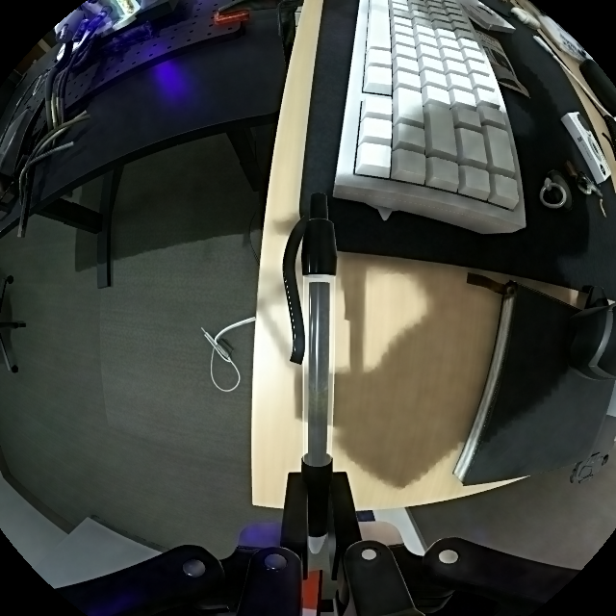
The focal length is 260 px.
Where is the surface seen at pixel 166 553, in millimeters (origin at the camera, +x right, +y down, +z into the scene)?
(-33, 57, 35)

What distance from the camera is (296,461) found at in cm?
14.9

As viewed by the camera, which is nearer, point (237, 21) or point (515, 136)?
point (515, 136)

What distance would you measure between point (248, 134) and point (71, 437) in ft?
5.645

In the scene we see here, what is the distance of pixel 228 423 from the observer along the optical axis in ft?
2.973

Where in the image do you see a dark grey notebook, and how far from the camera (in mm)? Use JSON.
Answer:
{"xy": [505, 441], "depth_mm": 131}

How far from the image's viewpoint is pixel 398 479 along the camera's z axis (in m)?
0.149

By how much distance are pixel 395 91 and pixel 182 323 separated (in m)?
0.967

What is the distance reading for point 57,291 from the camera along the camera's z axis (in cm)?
90.9

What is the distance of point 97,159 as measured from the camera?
0.180m

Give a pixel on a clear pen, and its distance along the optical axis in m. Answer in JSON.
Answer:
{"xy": [318, 474], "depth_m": 0.074}

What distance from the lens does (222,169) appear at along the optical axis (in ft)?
2.942

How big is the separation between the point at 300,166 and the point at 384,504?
0.797 ft

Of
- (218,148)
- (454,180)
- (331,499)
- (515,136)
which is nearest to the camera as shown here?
(331,499)

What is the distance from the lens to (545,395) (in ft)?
0.429

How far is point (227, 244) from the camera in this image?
0.899 m

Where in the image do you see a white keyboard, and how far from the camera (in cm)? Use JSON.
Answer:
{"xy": [428, 72], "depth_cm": 11.0}

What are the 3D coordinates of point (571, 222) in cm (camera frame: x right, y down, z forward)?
(24.0, -7.8, 14.2)

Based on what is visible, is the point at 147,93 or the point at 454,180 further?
the point at 147,93

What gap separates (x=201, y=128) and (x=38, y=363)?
1.717 m
